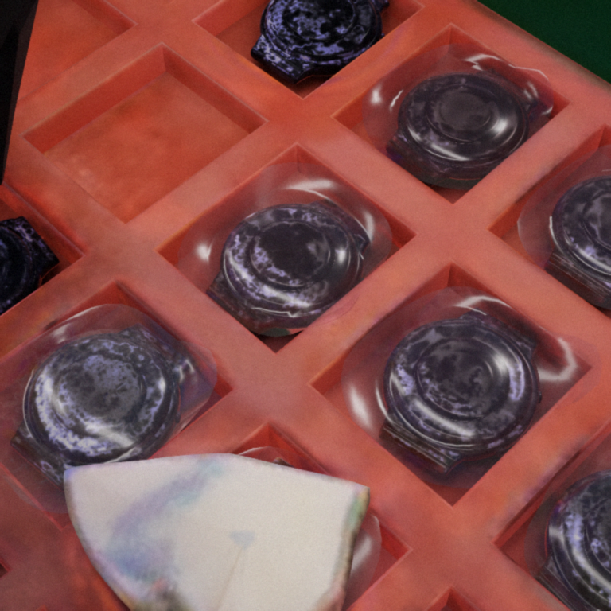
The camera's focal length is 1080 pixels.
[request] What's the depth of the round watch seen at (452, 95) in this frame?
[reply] Close to 386 mm.
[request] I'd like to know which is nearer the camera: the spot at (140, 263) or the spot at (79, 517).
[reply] The spot at (79, 517) is closer.
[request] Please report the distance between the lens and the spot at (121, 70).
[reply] It's 397 mm away.
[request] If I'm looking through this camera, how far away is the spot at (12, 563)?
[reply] It's roughly 296 mm from the lens.
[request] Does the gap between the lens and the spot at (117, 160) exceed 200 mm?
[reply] Yes
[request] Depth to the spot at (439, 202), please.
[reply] Looks like 361 mm.
